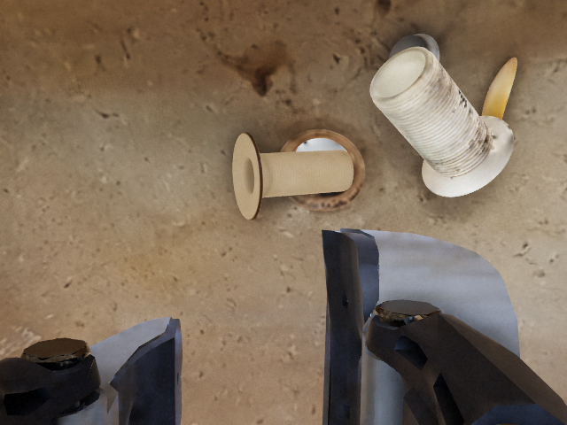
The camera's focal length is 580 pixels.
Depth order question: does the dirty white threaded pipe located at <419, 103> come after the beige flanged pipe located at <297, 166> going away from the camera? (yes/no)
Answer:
no
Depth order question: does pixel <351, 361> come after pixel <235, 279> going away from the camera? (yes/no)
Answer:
no
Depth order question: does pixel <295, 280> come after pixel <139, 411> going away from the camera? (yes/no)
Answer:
yes
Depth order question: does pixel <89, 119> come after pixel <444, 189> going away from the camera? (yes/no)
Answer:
yes
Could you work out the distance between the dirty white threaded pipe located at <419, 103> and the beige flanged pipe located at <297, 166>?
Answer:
Best guess: 4.1 inches.
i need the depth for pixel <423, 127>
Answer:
Roughly 11.9 inches.
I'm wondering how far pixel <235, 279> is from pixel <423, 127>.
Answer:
The distance is about 7.9 inches.
